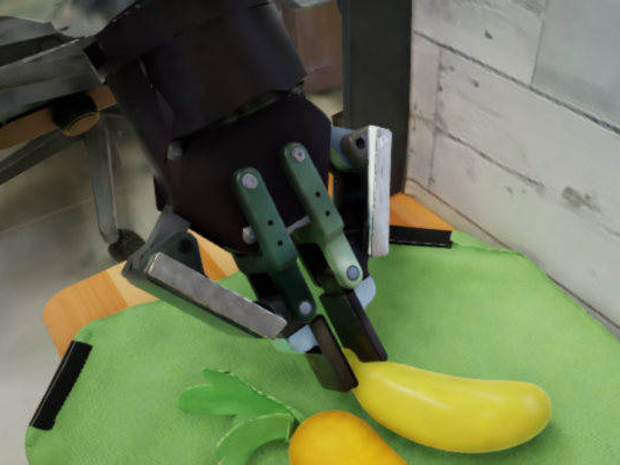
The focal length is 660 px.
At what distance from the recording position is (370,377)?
282 mm

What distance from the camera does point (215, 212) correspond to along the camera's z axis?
25.6 centimetres

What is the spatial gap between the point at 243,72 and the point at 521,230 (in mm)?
209

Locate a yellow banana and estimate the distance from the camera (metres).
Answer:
(420, 399), 0.268 metres

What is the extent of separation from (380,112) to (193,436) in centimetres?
21.9

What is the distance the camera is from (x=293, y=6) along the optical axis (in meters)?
1.593

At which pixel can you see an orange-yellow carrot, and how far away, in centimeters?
(276, 420), 30.2 centimeters

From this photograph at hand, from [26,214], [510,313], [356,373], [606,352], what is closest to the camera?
[356,373]

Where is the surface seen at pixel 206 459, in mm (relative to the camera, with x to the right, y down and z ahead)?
(-49, 109, 317)

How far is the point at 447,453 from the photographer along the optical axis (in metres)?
0.307

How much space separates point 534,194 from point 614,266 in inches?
2.24

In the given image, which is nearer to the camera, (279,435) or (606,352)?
(279,435)

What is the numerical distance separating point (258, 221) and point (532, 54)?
0.164 meters

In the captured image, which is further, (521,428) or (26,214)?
(26,214)

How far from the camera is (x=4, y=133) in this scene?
29.3 centimetres

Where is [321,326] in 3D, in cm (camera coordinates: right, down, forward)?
(0.5, 3.9, 27.7)

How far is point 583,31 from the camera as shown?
0.946ft

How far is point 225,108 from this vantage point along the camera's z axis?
23.7cm

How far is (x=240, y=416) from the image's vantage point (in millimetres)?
328
